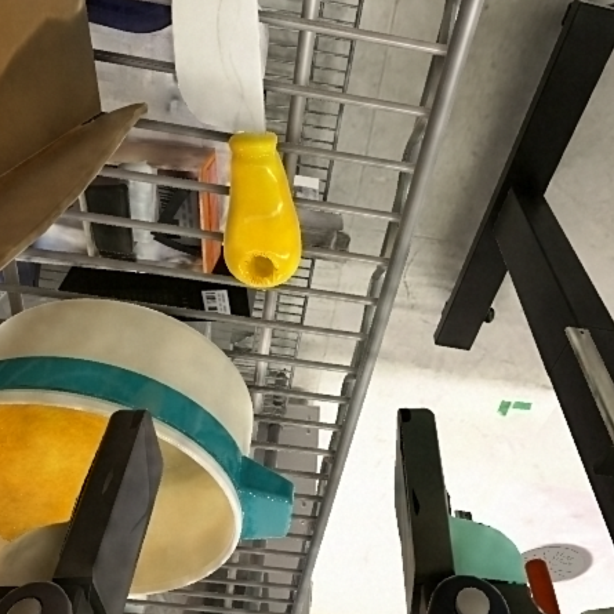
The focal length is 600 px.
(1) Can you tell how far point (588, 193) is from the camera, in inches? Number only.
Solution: 39.1
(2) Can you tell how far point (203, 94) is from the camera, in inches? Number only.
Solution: 7.1
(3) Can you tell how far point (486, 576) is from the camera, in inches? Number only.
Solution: 4.0
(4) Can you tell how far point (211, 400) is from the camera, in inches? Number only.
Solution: 8.9
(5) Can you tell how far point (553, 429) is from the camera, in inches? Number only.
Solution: 54.7
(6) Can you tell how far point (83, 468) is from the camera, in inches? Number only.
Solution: 9.0
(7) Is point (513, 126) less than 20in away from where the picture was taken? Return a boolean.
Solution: False
